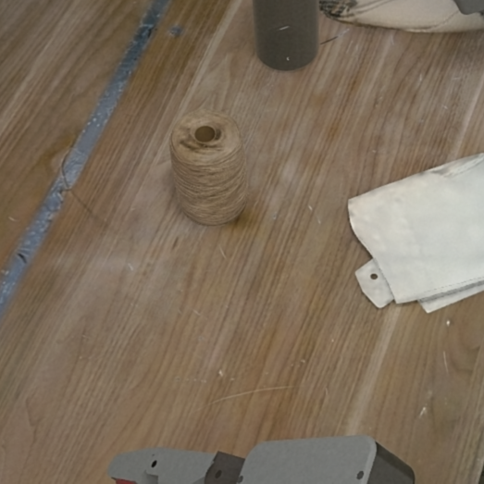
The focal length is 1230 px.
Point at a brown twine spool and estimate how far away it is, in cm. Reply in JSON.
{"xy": [212, 141], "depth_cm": 111.5}
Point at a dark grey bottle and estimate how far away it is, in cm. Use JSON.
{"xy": [280, 37], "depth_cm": 124.7}
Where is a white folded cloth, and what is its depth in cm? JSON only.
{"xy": [459, 257], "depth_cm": 114.1}
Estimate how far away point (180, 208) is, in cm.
120.2
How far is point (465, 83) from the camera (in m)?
1.275
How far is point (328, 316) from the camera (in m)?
1.126
